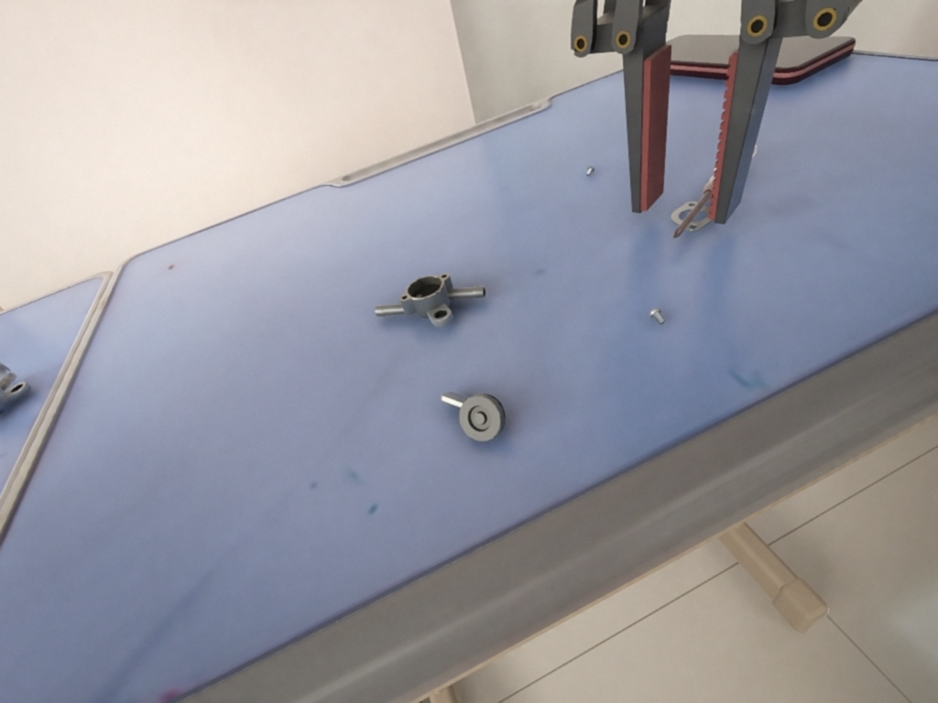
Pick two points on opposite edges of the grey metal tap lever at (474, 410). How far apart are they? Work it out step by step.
True size ≈ 1.6 cm
Edge pixels: (459, 422), (494, 396)
Size in pixels = sqrt((494 - 459)^2 + (422 - 396)^2) = 44 px
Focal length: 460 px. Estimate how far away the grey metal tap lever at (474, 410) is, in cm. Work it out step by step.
Distance from the camera = focal length * true size / size in pixels = 460 * 1.6 / 44 = 16.7 cm
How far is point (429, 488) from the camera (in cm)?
16.0
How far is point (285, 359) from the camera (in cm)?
23.5
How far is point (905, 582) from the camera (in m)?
0.709
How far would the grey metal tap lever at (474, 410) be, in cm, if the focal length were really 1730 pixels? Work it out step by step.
Distance from the camera = focal length * true size / size in pixels = 1730 * 1.6 / 44 = 62.9 cm
